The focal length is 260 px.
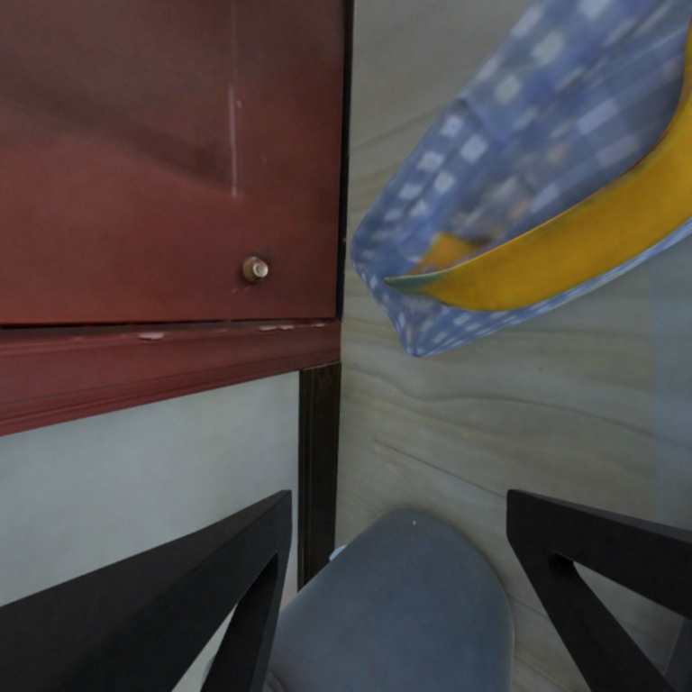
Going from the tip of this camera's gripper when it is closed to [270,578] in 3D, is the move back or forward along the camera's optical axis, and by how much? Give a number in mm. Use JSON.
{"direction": "back", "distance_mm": 17}

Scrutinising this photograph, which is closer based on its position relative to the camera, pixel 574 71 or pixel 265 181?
pixel 574 71

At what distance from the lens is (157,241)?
25.0cm

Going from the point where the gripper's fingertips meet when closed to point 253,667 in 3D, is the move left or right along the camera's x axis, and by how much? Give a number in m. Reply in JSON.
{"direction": "left", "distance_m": 0.031}

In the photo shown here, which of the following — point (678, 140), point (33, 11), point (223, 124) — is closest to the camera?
point (678, 140)

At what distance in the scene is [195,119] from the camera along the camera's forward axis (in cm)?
26.0

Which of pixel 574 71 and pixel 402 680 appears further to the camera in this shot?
pixel 402 680

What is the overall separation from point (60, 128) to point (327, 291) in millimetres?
311

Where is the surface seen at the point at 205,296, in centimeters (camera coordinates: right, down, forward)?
(-15.9, -5.6, 29.1)

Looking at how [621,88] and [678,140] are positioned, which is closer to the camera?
[678,140]

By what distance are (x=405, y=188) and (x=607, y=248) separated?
11.7 centimetres

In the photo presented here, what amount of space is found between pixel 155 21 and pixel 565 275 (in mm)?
389

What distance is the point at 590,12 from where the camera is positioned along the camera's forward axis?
0.112 m

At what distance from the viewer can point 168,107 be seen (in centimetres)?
24.3

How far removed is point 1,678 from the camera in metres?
0.015

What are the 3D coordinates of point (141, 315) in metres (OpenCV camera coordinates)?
(-0.199, -0.029, 0.249)

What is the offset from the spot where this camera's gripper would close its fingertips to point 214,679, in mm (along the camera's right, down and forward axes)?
(-37, 9, -29)

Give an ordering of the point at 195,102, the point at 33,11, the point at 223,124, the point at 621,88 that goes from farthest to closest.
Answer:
the point at 223,124
the point at 195,102
the point at 33,11
the point at 621,88

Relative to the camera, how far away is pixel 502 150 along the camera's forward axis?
0.459ft

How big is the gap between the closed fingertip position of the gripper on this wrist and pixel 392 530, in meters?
0.355

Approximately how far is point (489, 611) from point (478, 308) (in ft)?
1.198

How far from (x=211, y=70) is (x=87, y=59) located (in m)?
0.108

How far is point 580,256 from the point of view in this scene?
10.9 centimetres

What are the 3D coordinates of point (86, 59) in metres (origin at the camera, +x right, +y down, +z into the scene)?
(-0.204, -0.226, 0.202)

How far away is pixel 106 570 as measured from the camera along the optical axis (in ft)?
0.090

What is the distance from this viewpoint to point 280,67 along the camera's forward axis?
0.318 m

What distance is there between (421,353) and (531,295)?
88 millimetres
